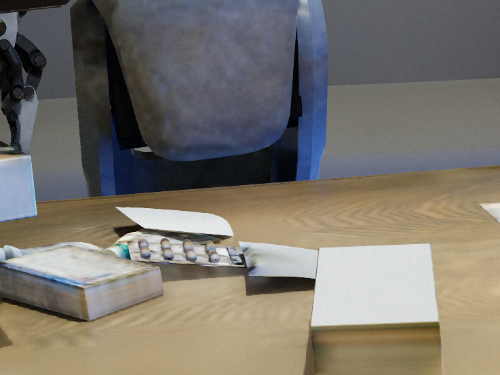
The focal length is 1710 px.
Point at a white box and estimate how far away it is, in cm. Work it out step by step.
Position in the image: (361, 354)
Endpoints: (310, 329), (439, 324)
Size in pixels = sqrt((439 - 310)^2 + (329 - 324)^2) = 129 px
Physical size: about 7.5 cm
Depth = focal length * physical size / size in pixels = 1710 * 7.5 / 129 = 99.4 cm
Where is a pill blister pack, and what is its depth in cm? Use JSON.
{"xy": [166, 256], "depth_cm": 127.2}
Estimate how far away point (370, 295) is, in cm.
104.9
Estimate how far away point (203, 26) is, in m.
1.531
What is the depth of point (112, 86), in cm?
163.2
